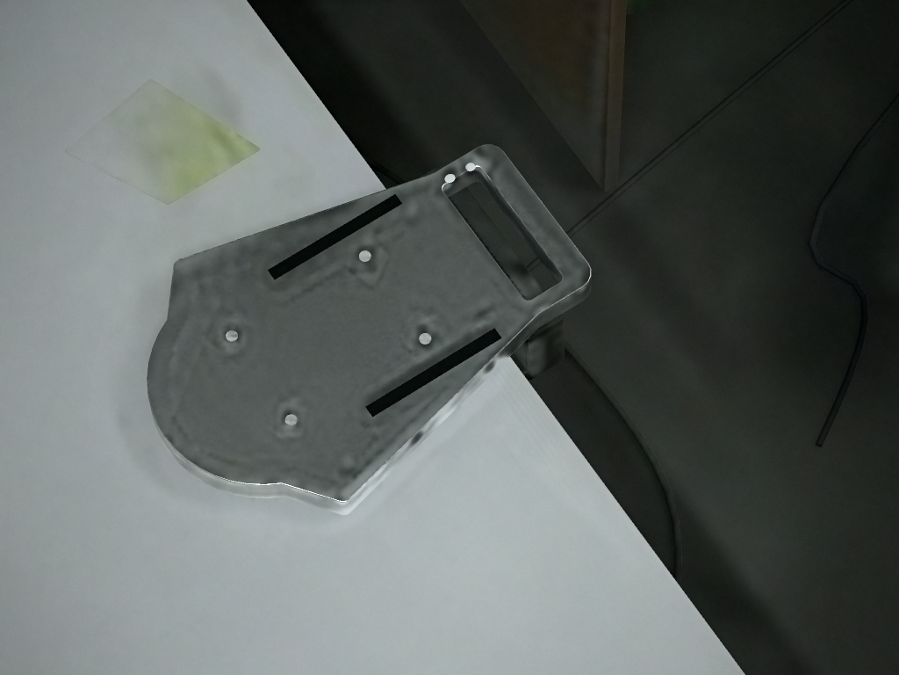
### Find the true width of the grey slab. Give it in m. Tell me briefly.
About 0.17 metres, judging by the image.

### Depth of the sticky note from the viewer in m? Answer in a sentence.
It's 2.29 metres away.

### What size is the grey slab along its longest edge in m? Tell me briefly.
Estimated 0.28 metres.

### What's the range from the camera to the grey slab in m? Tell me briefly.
Approximately 2.19 metres.

